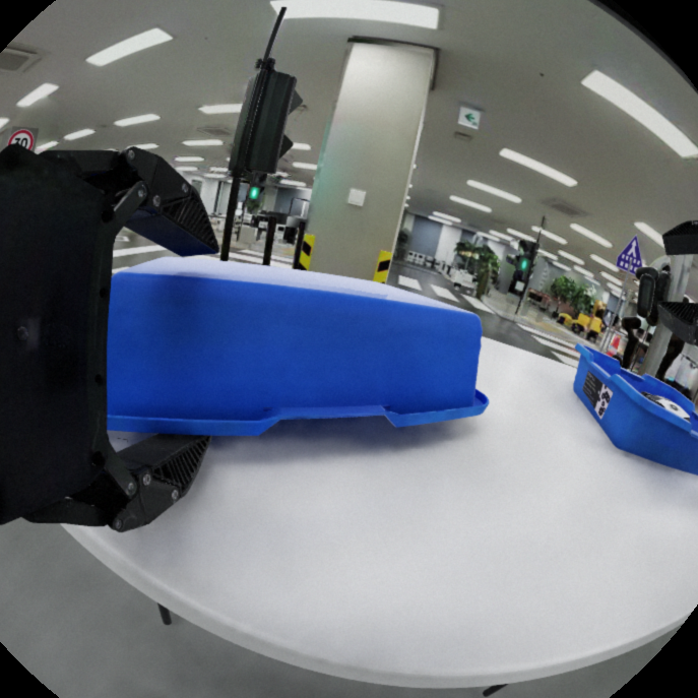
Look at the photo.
Report the depth difference of the blue bin near (169, 355) with respect to the surface at (125, 153).
Answer: 6.8 centimetres
In this image, is the surface at (153, 359) over 30 centimetres away from the camera?
Answer: no
How far is the surface at (518, 377) beyond the surface at (411, 309) as seen from the camera?
Answer: 23.2 centimetres
How far into the scene is the surface at (24, 408), counting from the camera?
Answer: 3.7 centimetres
distance from camera to the surface at (364, 500)?
Answer: 16.6 centimetres
